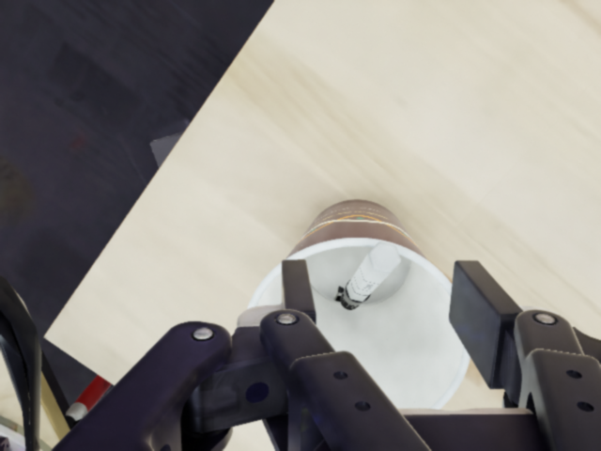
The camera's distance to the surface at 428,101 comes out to 287mm.
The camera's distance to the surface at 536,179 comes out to 294mm.
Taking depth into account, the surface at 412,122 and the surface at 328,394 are 223mm apart.
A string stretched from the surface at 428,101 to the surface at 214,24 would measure 936mm.
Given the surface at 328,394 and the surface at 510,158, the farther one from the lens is the surface at 510,158.
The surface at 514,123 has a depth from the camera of 286mm.
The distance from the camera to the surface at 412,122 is 291mm.
